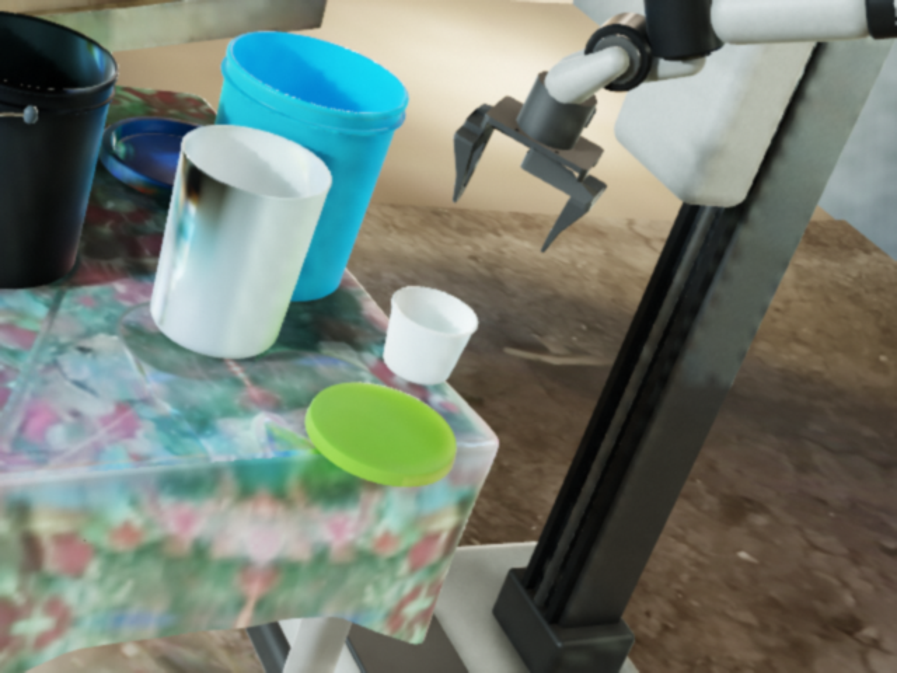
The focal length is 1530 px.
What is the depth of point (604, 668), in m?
2.072
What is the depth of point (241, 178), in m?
1.421
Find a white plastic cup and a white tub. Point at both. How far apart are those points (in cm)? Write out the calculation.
White plastic cup: at (423, 311), depth ≈ 149.0 cm
White tub: at (219, 255), depth ≈ 132.0 cm
Difference in the image plane ≈ 18.0 cm
Depth difference = 149.0 - 132.0 = 17.0 cm
Straight-line distance = √(difference in the image plane² + depth difference²) = √(18.0² + 17.0²) = 24.8 cm
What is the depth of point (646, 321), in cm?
187.2
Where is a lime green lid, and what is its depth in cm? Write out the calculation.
Position in the image: (393, 426)
Edge pixels: (307, 410), (455, 459)
Apparent size = √((455 - 307)² + (459 - 410)²) = 156 px
Real size ≈ 13.6 cm
Depth = focal length × real size / apparent size = 1530 × 13.6 / 156 = 133.4 cm
